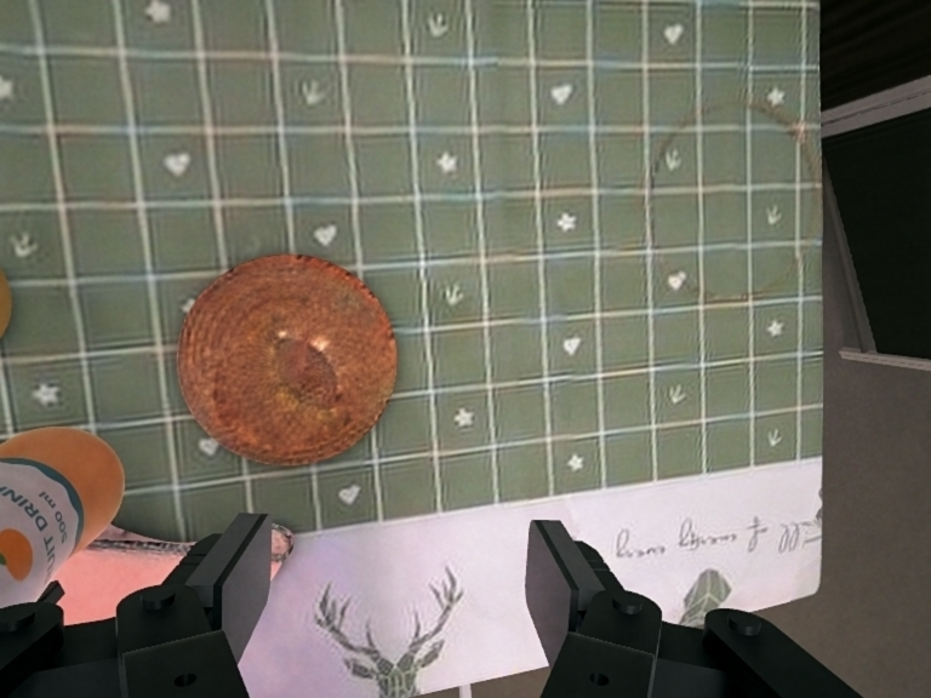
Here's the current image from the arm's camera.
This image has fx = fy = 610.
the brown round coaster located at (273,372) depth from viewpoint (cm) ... 44.0
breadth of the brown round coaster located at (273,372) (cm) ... 15.4
